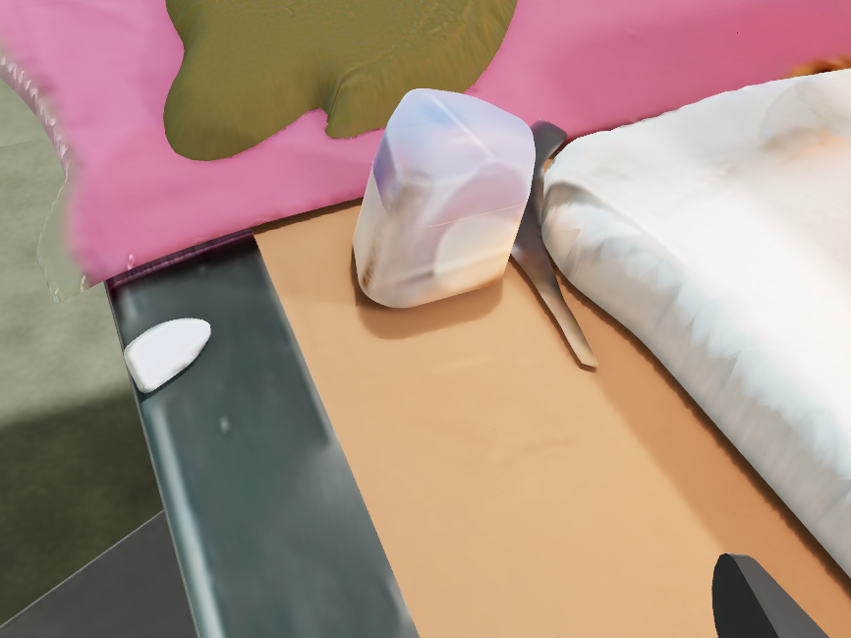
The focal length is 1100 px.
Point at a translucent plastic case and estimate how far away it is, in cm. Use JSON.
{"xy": [391, 256], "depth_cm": 36.4}
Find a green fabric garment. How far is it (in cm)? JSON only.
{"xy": [364, 4], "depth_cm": 48.0}
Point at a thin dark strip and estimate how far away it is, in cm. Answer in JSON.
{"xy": [538, 260], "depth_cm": 38.5}
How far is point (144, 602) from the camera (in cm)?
66.8
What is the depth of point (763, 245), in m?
0.353
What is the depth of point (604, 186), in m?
0.380
